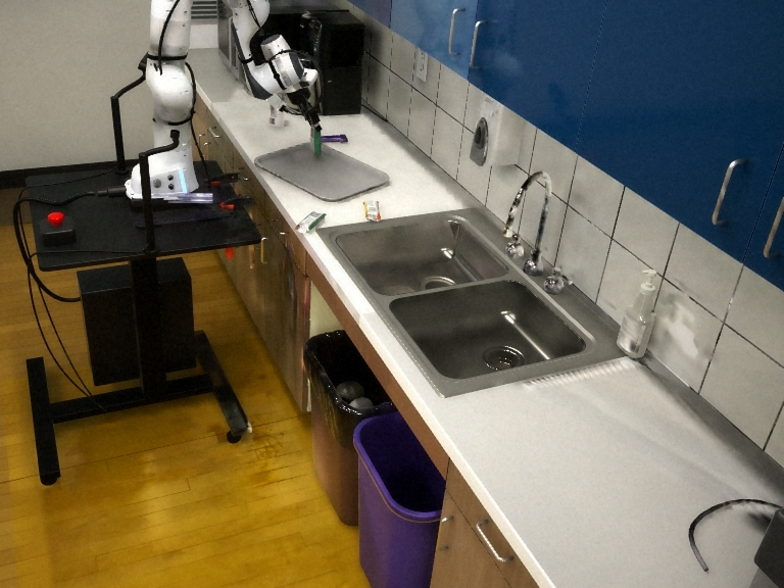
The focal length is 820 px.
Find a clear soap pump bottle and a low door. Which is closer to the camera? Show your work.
Clear soap pump bottle: pixel (641, 314), depth ~ 196.5 cm
Low door: pixel (291, 312), depth ~ 280.8 cm
Comparison: 196.5 < 280.8
Closer to the camera: clear soap pump bottle
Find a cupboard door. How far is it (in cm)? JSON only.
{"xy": [509, 46], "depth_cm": 175.0}
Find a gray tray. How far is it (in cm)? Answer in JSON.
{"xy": [337, 186], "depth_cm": 272.4}
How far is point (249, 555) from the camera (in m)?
2.470
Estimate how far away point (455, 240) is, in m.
2.607
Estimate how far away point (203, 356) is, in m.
3.138
